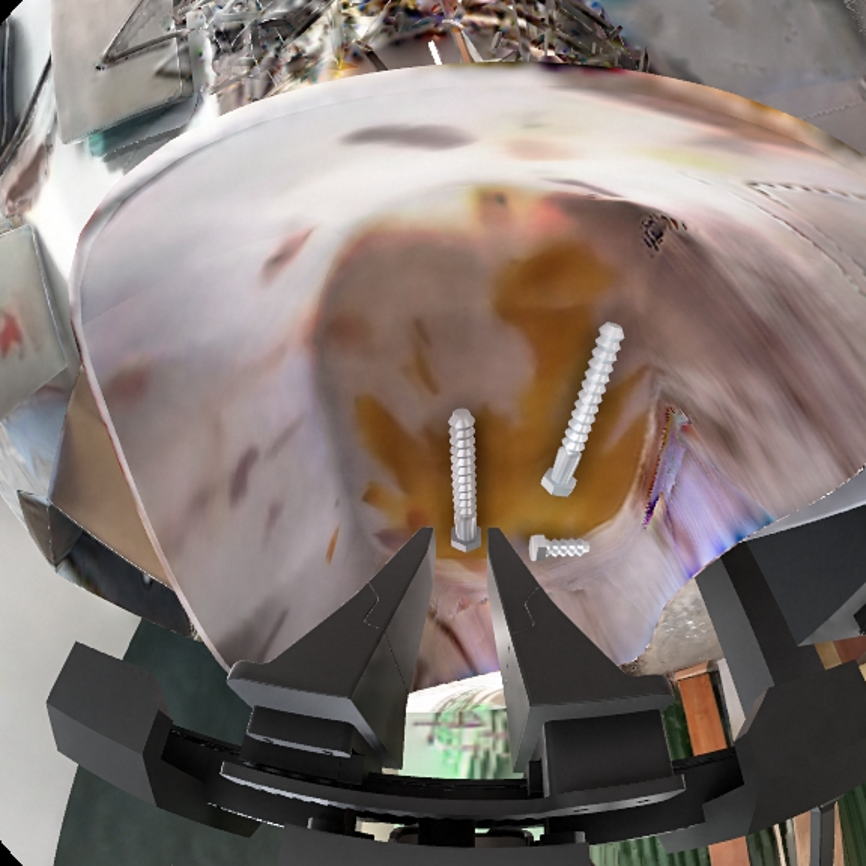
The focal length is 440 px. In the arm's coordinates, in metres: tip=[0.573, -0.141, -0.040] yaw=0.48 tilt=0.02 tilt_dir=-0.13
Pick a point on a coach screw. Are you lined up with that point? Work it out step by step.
Coach screw: pixel (603, 357)
Where the gripper would land: (461, 515)
Error right in the picture ~ 0.040 m
Error up in the picture ~ 0.057 m
Picture right, in the arm's axes = (cos(yaw), sin(yaw)) = (cos(0.48), sin(0.48)) = (0.887, 0.462)
Picture up, in the arm's axes = (-sin(yaw), cos(yaw)) = (-0.462, 0.887)
Move = error right * picture right + error up * picture up = 0.040 * (0.887, 0.462) + 0.057 * (-0.462, 0.887) = (0.009, 0.069) m
Goal = tip + move = (0.573, -0.141) + (0.009, 0.069) = (0.582, -0.072) m
Distance to move = sqrt(0.009**2 + 0.069**2) = 0.070 m
Lined up (within 0.02 m)? 0.070 >= 0.02, so no
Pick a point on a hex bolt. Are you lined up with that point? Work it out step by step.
Hex bolt: pixel (460, 453)
Where the gripper would land: (461, 515)
Error right in the picture ~ 0.000 m
Error up in the picture ~ 0.026 m
Picture right, in the arm's axes = (cos(yaw), sin(yaw)) = (cos(0.48), sin(0.48)) = (0.887, 0.462)
Picture up, in the arm's axes = (-sin(yaw), cos(yaw)) = (-0.462, 0.887)
Move = error right * picture right + error up * picture up = 0.000 * (0.887, 0.462) + 0.026 * (-0.462, 0.887) = (-0.012, 0.023) m
Goal = tip + move = (0.573, -0.141) + (-0.012, 0.023) = (0.561, -0.118) m
Distance to move = sqrt((-0.012)**2 + 0.023**2) = 0.026 m
Lined up (within 0.02 m)? 0.026 >= 0.02, so no
